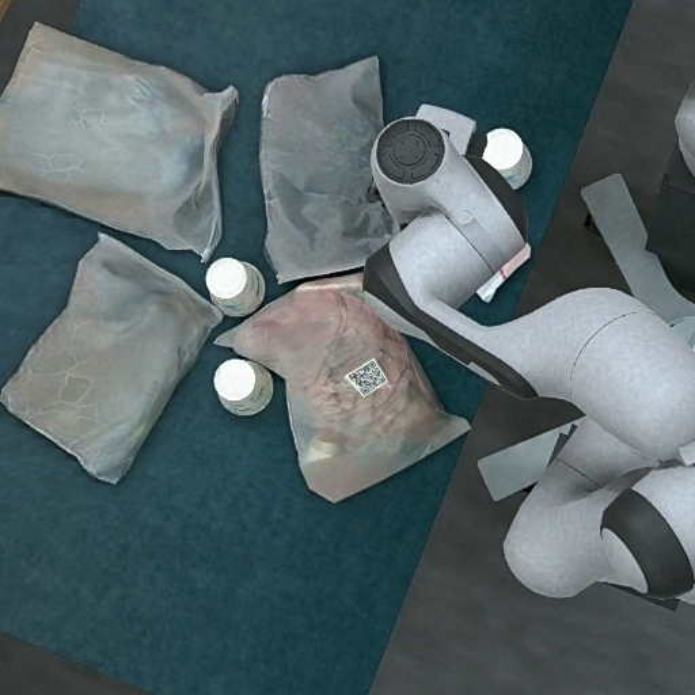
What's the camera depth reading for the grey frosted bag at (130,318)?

230 centimetres

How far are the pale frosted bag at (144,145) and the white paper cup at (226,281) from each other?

22 centimetres

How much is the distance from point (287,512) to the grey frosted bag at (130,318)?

32 centimetres

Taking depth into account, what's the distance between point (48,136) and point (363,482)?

62 centimetres

